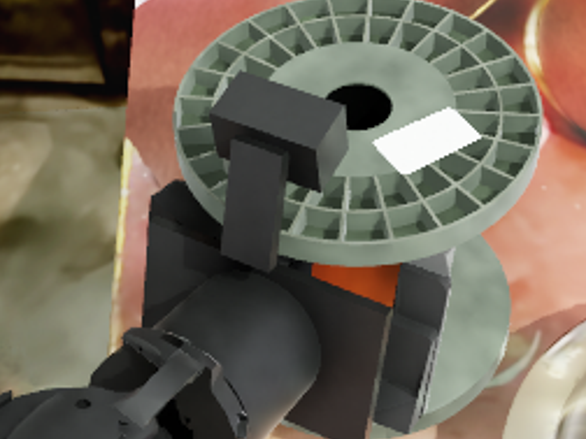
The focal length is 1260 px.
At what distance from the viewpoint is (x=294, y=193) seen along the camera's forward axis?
49.2 centimetres

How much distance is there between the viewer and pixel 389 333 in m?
0.487

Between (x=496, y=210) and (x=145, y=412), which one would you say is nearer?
(x=145, y=412)

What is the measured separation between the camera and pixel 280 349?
0.455 meters

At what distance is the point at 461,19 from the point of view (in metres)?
0.544

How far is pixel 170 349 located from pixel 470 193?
5.48 inches

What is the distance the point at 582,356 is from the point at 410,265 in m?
0.117

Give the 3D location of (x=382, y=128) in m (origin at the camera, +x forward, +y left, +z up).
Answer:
(0.498, -0.035, 0.036)

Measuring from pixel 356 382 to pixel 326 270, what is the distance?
65 millimetres

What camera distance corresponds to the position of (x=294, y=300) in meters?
0.471

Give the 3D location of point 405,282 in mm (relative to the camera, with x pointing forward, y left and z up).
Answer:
(481, -43, -24)

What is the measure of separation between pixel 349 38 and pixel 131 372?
19.4 centimetres

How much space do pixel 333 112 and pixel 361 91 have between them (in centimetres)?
9.1

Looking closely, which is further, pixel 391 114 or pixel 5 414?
pixel 391 114

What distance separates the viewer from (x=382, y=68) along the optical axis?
52.2 centimetres

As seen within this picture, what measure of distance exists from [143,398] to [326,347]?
0.340 feet

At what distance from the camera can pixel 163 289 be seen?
50.2 centimetres

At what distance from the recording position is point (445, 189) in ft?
1.557

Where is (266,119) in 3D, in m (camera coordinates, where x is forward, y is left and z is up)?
(0.433, 0.009, 0.034)

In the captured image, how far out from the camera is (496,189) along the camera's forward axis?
0.486m
